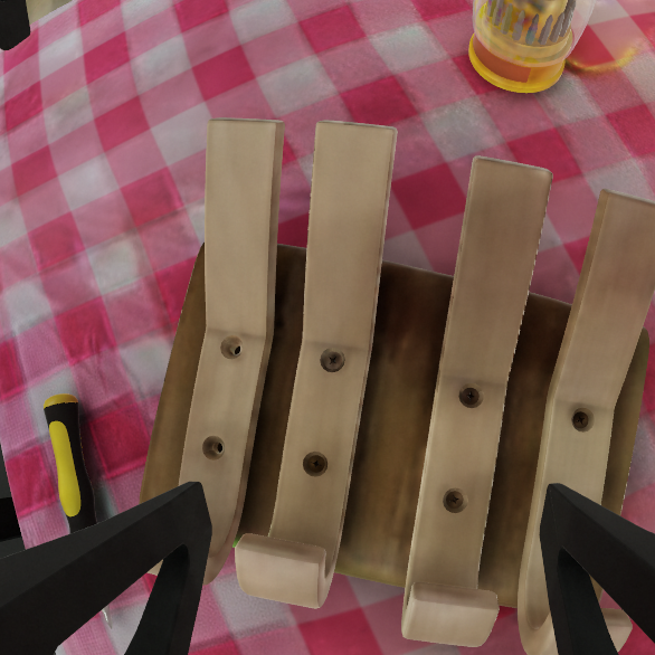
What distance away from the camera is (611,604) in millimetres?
203

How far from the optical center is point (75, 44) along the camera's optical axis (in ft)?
1.033

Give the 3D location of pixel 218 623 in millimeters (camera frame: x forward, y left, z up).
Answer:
(225, 54, -134)

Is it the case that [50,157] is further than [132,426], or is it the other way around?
[50,157]

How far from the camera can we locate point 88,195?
283 millimetres

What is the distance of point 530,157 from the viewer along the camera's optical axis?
255 millimetres

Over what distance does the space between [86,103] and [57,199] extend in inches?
2.55

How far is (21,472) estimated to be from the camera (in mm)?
253

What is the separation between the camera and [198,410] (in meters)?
0.197

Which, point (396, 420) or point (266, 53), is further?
point (266, 53)

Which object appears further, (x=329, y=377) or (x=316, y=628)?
(x=316, y=628)

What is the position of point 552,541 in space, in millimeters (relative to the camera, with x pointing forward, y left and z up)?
(97, -45, -42)

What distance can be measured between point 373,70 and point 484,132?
69 mm

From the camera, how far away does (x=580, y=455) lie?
175 millimetres

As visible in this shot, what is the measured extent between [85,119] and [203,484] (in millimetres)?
235

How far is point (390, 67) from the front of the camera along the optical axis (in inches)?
10.82

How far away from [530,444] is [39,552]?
169 mm
